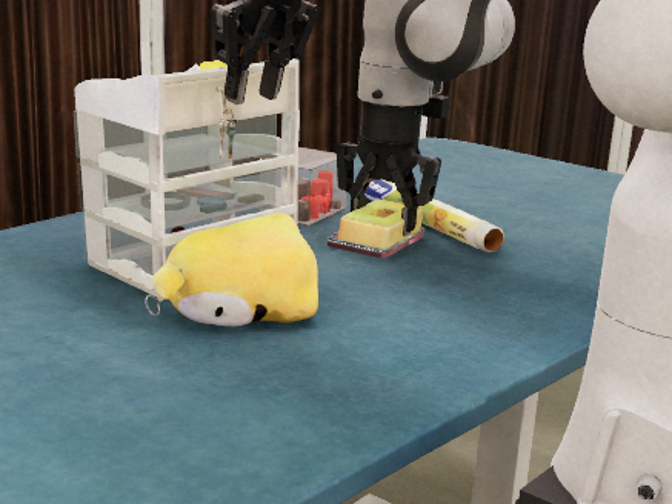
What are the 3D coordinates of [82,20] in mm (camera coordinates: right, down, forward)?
(-428, -391, 1761)

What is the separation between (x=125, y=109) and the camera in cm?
111.3

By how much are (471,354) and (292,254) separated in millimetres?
205

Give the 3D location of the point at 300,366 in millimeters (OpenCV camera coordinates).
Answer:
(-34, 109, 1000)

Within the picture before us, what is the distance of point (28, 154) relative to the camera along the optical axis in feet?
5.531

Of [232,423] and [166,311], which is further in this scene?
[166,311]

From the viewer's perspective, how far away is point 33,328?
1.047 m

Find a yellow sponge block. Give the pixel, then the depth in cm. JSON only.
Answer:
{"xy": [363, 223], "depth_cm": 132.4}

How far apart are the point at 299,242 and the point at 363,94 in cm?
27.8

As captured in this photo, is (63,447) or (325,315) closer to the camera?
(63,447)

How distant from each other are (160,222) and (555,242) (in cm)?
57.4

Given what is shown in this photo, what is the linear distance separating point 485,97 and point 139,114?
44.30 inches

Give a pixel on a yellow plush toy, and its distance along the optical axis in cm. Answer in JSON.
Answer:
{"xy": [226, 263], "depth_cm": 103.9}

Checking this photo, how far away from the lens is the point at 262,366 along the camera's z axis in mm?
995

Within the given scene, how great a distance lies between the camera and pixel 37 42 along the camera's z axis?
166.2 cm

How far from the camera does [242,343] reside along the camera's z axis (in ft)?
3.424

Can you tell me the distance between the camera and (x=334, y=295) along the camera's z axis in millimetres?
1186

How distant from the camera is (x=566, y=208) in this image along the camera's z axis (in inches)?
62.79

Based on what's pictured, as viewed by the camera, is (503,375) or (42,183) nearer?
(503,375)

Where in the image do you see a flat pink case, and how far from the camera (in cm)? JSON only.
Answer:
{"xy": [386, 254], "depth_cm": 132.1}
